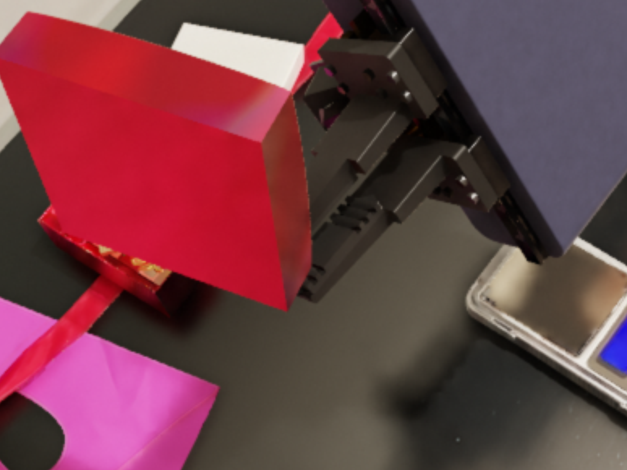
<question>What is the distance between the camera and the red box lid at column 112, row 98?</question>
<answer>approximately 11 inches</answer>
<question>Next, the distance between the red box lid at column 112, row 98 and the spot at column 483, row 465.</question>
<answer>approximately 11 inches</answer>
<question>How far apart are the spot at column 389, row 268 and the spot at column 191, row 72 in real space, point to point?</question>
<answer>approximately 11 inches</answer>
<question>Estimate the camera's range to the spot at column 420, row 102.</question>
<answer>approximately 13 inches</answer>
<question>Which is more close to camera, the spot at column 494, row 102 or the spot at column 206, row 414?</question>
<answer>the spot at column 494, row 102</answer>
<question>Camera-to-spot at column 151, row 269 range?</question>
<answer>approximately 21 inches</answer>
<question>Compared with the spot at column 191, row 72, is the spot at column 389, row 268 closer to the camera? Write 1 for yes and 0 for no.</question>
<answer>0</answer>
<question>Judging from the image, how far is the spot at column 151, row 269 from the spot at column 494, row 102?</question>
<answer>approximately 10 inches</answer>
